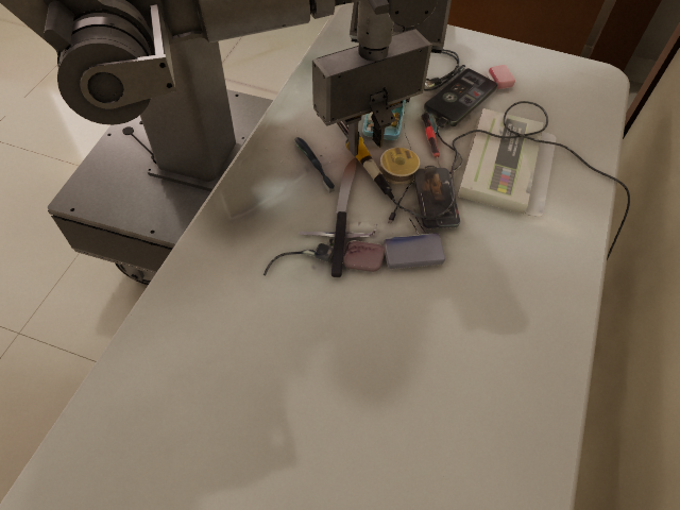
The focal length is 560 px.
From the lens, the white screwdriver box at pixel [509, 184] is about 87.6 cm away.
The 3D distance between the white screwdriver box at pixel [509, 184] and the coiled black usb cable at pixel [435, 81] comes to 27.7 cm.
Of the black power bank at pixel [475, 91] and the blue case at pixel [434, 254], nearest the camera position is the blue case.
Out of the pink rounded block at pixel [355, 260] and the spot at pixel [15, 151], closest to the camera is the pink rounded block at pixel [355, 260].
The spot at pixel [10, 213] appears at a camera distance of 177.1 cm.
